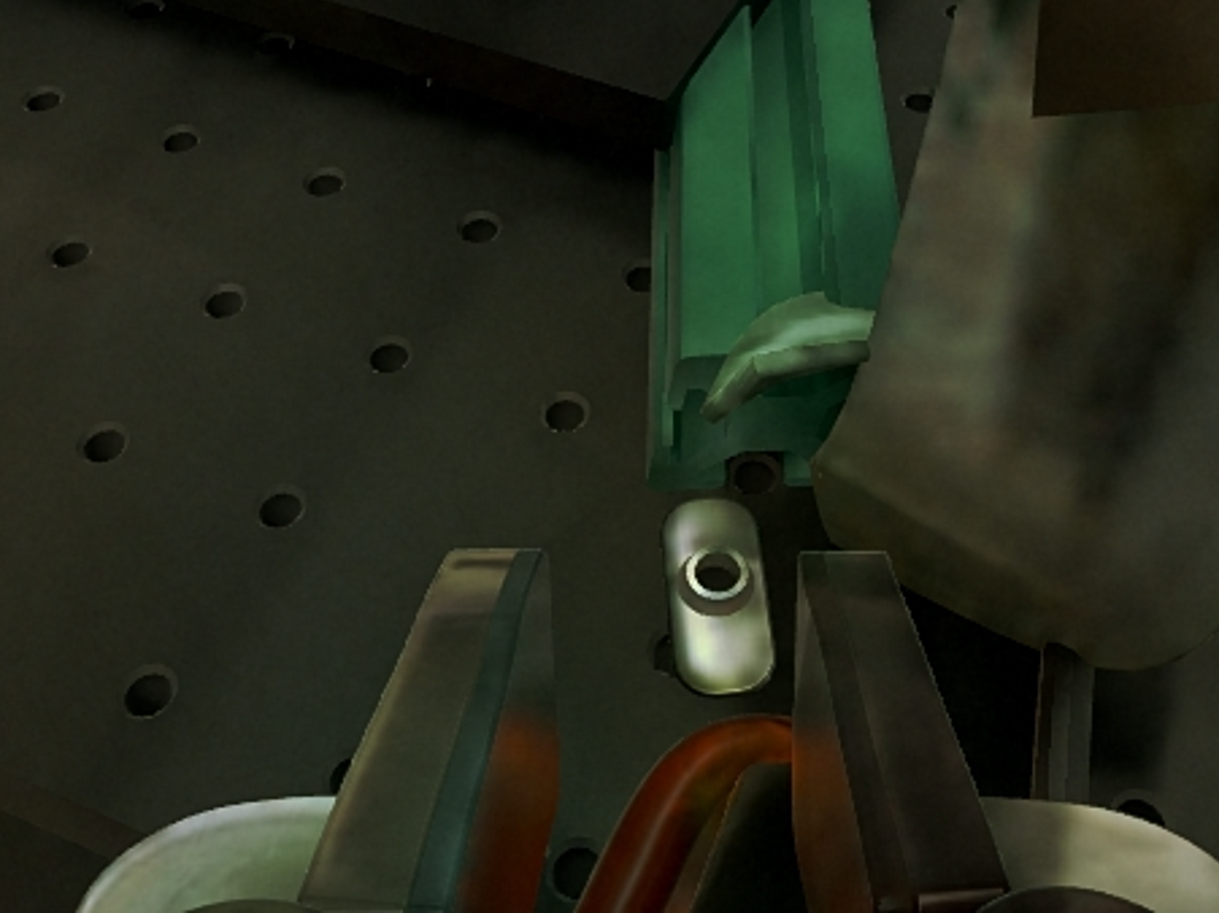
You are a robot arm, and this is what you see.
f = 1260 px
How wide must the gripper open to fit around the oblong metal plate? Tell me briefly.

To fit around the oblong metal plate, the fingers should spread 12 millimeters.

